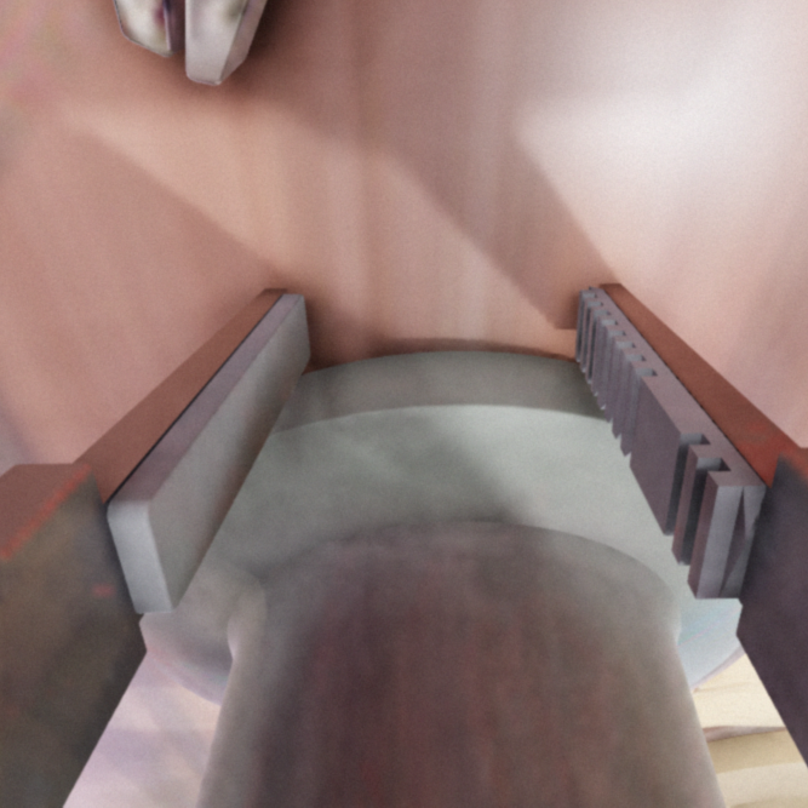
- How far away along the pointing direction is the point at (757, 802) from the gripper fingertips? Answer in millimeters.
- Around 52 millimeters
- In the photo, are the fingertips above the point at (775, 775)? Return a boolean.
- True
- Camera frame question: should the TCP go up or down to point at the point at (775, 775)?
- Down
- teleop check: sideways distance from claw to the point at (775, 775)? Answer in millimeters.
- Right: 127 millimeters
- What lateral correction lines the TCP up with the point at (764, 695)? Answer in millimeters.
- Right: 109 millimeters
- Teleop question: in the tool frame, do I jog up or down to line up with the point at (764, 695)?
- Down
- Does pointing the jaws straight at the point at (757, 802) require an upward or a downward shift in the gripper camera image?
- Down
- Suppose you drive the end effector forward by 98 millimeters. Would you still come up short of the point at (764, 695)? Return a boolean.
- False
